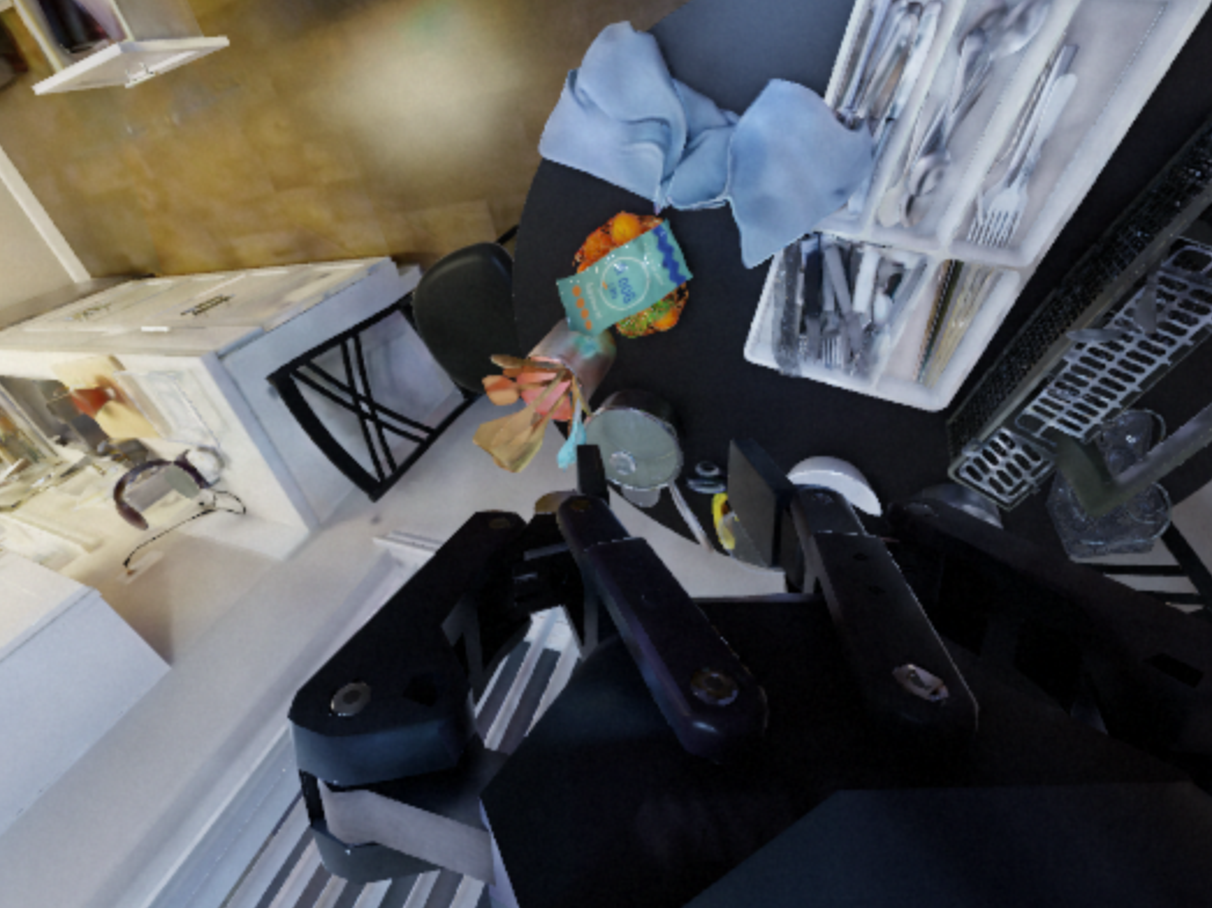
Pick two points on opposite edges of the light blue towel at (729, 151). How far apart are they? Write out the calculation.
Real span ≈ 40.5 cm
Opposite edges: (577, 68), (836, 210)
Apparent span = √((836 − 577)² + (210 − 68)²) = 295 px
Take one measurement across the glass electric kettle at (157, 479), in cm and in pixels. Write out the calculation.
Real span ≈ 18.2 cm
Opposite edges: (143, 461), (180, 509)
Apparent span = √((180 − 143)² + (509 − 461)²) = 61 px
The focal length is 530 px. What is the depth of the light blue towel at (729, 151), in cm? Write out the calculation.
Depth = focal length × real span ÷ apparent span = 530 × 40.5 ÷ 295 = 72.8 cm
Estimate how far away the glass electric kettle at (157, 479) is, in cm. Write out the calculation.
Depth = focal length × real span ÷ apparent span = 530 × 18.2 ÷ 61 = 158.1 cm
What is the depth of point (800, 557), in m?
0.12
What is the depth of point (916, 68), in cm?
60.6
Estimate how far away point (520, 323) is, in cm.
106.6
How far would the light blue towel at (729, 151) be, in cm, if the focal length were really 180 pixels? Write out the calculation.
Depth = focal length × real span ÷ apparent span = 180 × 40.5 ÷ 295 = 24.7 cm
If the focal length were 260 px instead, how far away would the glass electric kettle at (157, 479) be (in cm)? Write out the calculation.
Depth = focal length × real span ÷ apparent span = 260 × 18.2 ÷ 61 = 77.6 cm
